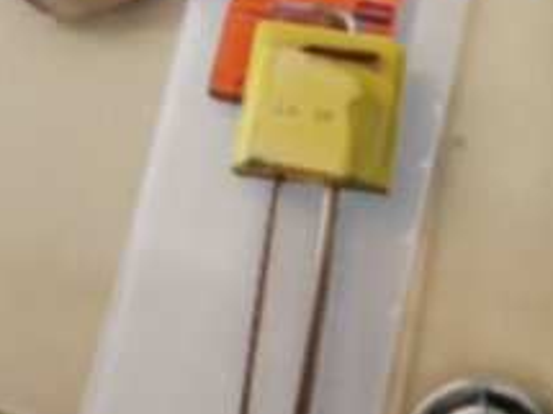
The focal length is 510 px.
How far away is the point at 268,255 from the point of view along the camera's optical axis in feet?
0.561

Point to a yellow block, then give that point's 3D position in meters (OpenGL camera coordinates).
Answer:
[348, 91], at (0.024, 0.034, -0.169)

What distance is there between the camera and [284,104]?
0.175 metres

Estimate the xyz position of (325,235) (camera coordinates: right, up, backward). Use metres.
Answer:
(0.016, -0.009, -0.165)

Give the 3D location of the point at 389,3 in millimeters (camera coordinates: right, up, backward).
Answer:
(42, 69, -191)

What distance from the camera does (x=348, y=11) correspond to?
188mm

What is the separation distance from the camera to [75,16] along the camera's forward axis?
236mm

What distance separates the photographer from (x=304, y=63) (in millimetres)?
176

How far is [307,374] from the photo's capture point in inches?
6.12

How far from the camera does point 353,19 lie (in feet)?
0.615

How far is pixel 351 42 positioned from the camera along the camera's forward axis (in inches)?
7.17
